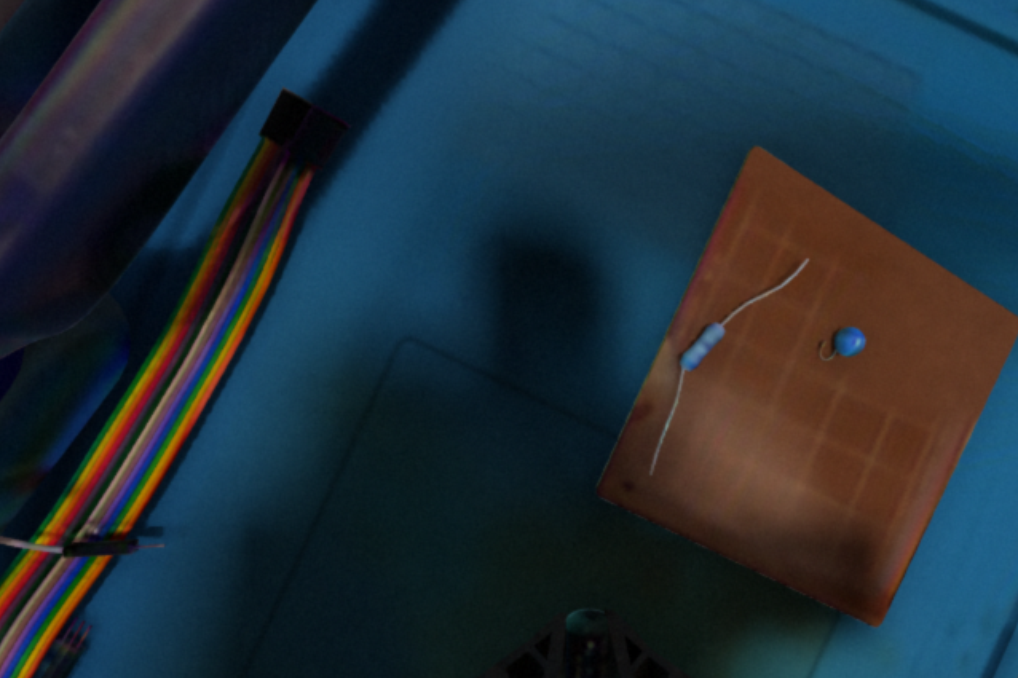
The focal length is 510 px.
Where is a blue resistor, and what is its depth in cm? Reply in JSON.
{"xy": [707, 339], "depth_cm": 11.2}
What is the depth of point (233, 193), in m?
0.117
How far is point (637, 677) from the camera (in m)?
0.074
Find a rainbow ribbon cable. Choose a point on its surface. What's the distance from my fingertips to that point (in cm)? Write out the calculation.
Where the fingertips would meet: pixel (587, 655), depth ≈ 9.7 cm
Rainbow ribbon cable: pixel (157, 388), depth ≈ 11.6 cm
Forward = object depth − fingertip depth = 11.6 − 9.7 = 1.9 cm
Right of the fingertips ≈ -9.8 cm
Down from the fingertips ≈ -4.7 cm
Distance = √(forward² + right² + down²) = √(1.9² + (-9.8)² + (-4.7)²) = 11.0 cm
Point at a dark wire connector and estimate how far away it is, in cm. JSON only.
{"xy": [61, 648], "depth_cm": 11.5}
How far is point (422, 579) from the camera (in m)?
0.119
